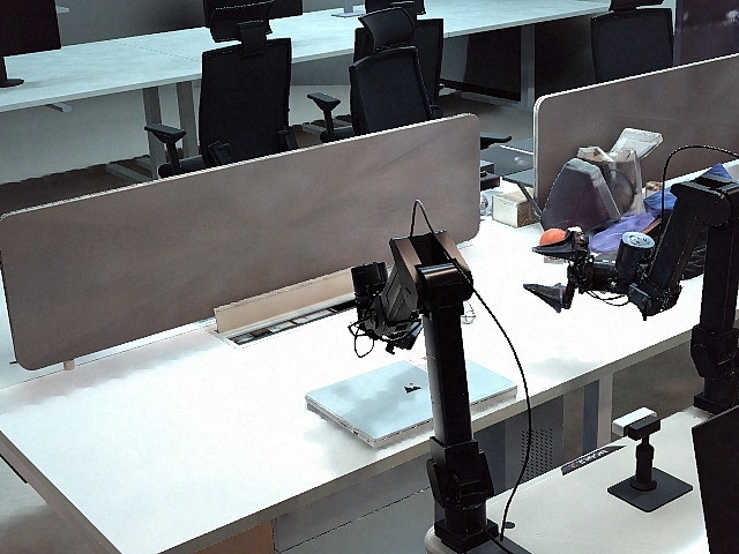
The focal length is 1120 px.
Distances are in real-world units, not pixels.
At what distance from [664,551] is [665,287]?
55.5 cm

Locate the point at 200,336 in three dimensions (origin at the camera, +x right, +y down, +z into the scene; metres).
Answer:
(-0.358, 0.126, 2.384)

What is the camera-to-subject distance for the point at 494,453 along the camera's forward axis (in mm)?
2607

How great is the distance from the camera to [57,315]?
220.6cm

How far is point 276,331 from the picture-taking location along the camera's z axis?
2389 mm

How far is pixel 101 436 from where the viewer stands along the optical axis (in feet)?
6.50

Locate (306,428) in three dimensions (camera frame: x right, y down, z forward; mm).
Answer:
(-111, 267, 1977)

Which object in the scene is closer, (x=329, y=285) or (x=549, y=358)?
(x=549, y=358)

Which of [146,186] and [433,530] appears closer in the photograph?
[433,530]

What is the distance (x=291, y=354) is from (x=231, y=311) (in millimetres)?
210

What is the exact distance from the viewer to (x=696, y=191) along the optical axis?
72.98 inches

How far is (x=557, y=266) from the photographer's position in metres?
2.69

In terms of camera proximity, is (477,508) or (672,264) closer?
(477,508)

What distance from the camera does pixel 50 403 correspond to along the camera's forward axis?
83.31 inches

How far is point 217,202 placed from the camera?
2357mm

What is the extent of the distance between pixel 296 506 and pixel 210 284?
74.7cm

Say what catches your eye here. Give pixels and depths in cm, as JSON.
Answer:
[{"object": "dark bag", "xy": [592, 196], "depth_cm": 285.0}, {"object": "closed laptop", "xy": [392, 396], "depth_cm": 202.9}]

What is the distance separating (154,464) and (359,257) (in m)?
0.90
